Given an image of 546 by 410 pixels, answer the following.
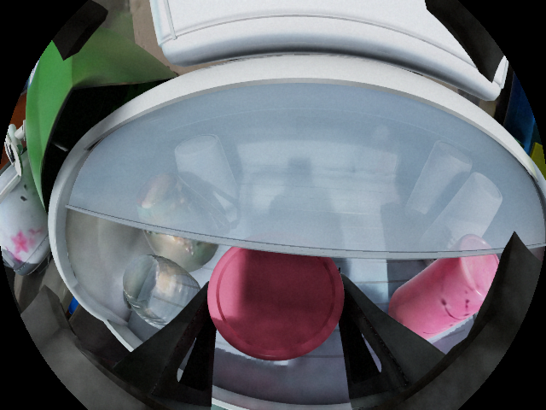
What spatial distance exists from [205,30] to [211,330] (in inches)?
6.26

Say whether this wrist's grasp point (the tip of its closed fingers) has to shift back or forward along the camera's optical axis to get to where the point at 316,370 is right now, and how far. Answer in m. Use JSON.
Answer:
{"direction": "forward", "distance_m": 0.031}

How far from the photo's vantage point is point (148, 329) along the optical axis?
0.154 m

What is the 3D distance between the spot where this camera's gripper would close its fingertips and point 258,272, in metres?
0.024

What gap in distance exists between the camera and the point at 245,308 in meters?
0.070

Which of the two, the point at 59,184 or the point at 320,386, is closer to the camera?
the point at 59,184

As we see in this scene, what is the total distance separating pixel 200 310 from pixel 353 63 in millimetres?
148

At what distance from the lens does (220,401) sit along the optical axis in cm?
8.6

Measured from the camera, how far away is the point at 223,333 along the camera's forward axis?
2.45 inches

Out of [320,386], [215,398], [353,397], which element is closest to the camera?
[353,397]

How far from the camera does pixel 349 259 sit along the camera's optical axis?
0.708ft

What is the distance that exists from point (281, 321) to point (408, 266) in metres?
0.219

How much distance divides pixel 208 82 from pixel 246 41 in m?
0.032

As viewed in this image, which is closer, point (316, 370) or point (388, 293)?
point (316, 370)

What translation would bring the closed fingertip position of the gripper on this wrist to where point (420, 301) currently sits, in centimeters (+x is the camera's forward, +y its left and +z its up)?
(1.8, -12.6, -3.9)

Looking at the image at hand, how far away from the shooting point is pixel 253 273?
8.0cm

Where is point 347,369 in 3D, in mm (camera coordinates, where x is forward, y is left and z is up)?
(66, -38, -84)

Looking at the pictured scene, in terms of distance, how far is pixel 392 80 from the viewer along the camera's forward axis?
7.3cm

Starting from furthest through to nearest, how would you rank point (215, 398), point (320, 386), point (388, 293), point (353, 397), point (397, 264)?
1. point (397, 264)
2. point (388, 293)
3. point (320, 386)
4. point (215, 398)
5. point (353, 397)

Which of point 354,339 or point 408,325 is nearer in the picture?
point 354,339

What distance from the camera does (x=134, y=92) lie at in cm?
24.3

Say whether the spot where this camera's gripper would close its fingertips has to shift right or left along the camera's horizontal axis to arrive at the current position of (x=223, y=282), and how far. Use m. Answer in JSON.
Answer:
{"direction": "left", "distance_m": 0.023}

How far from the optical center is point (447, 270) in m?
0.093

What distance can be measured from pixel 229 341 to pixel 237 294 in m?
0.021

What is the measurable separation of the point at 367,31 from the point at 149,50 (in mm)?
407

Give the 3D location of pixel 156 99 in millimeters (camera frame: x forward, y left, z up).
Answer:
(93, 75, 68)

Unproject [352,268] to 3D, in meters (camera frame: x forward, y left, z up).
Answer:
(0.206, -0.096, -0.076)
